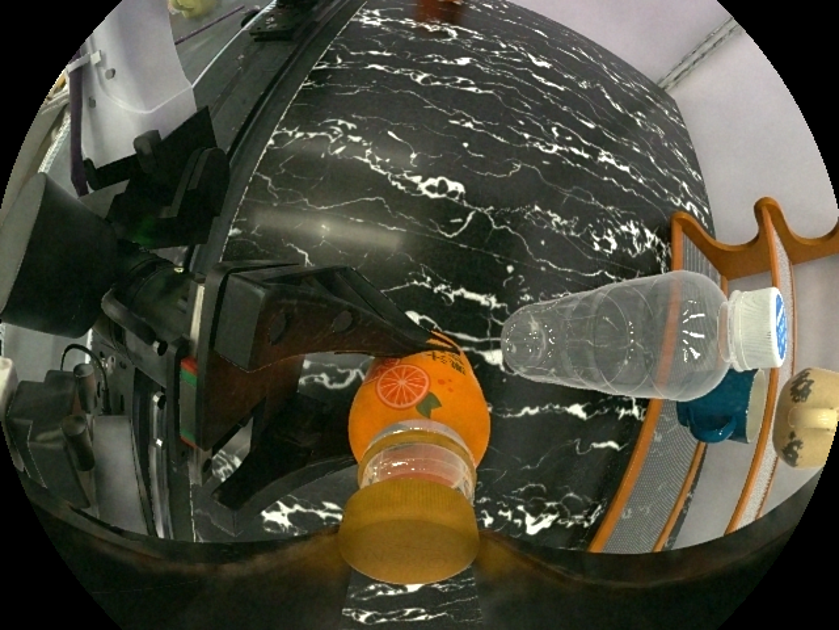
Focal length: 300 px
**Question:** The clear bottle @ (x=674, y=310): how far in front of the fingers, along the direction the hand points? Use a full sentence.
**Answer:** Only counting the approach direction, the clear bottle @ (x=674, y=310) is forward of the fingertip plane by 24mm.

**Question:** To center the clear bottle @ (x=674, y=310) on the gripper's axis, what sideways and vertical motion is required? Use a full sentence.
**Answer:** The horizontal and vertical correction to target the clear bottle @ (x=674, y=310) is 104mm right and 61mm up.

